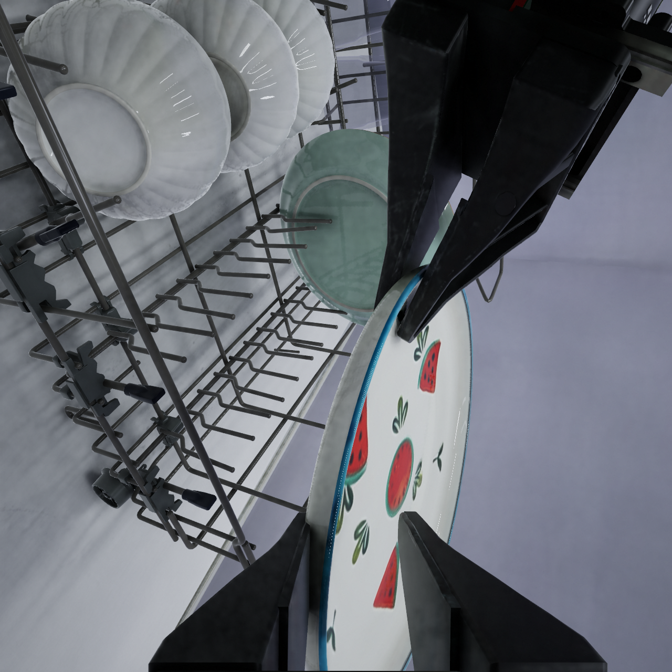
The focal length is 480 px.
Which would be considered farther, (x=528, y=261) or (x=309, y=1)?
(x=528, y=261)

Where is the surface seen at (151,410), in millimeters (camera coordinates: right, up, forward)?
(-171, -70, 444)

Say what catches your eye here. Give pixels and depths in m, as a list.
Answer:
- grey wire dish rack (60, 219): 0.288 m

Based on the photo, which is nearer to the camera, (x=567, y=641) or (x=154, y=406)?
(x=567, y=641)

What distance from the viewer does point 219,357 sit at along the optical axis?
1.519 ft

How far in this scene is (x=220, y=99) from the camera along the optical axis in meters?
0.272

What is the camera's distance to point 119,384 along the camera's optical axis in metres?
0.289

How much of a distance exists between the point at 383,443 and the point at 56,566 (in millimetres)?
319

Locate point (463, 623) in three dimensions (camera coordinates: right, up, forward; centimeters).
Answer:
(2.7, -6.0, 10.0)

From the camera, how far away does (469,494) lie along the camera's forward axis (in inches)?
23.97

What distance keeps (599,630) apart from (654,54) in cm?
54.6

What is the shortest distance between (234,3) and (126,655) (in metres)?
0.560

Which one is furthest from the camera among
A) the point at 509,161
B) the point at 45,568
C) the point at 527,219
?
the point at 45,568

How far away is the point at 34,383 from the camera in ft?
1.114

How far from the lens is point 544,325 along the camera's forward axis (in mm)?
795

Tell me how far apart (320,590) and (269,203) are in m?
0.485

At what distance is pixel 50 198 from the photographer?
29.2 cm

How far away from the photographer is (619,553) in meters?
0.526
